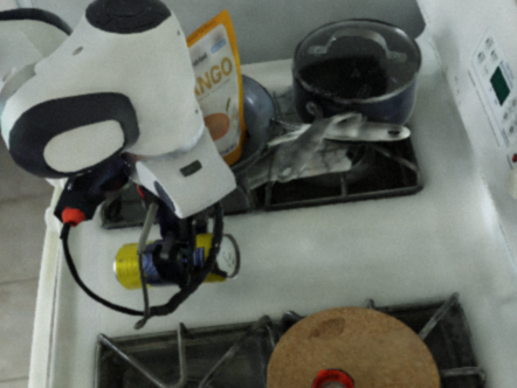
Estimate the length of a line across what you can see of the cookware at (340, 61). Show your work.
Actual span ~ 16.7 cm
Endpoints: (292, 66), (421, 55)
Span in the image = sqrt((421 - 292)**2 + (66 - 55)**2) = 129 px
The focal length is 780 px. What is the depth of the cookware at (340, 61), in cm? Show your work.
Depth = focal length * actual span / span in the image = 780 * 16.7 / 129 = 101.0 cm
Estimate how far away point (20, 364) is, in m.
2.003
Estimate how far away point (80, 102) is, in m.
0.641
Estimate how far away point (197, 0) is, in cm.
115.8
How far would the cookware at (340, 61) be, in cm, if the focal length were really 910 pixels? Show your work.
Depth = focal length * actual span / span in the image = 910 * 16.7 / 129 = 117.8 cm
